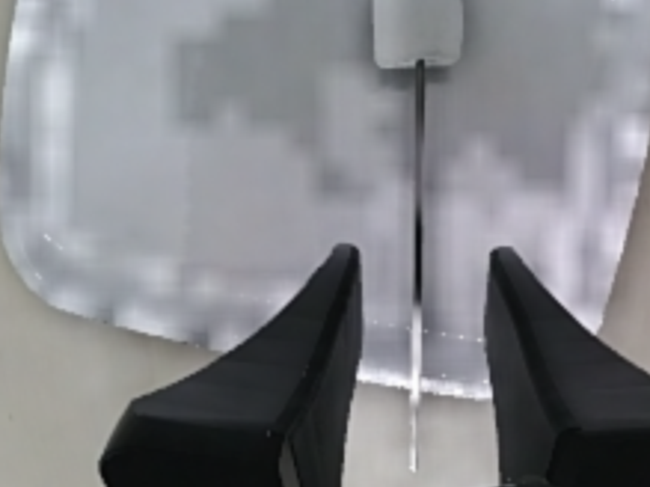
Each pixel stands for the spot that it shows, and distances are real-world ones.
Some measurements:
the spot at pixel <506, 295>–the spot at pixel <37, 203> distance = 151 millimeters
the spot at pixel <93, 438>–the spot at pixel <473, 1> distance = 202 millimeters
the spot at pixel <230, 152>–the spot at pixel <54, 446> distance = 146 millimeters
the spot at pixel <37, 203> observed depth = 168 millimeters
range to the spot at pixel <230, 152> = 156 millimeters
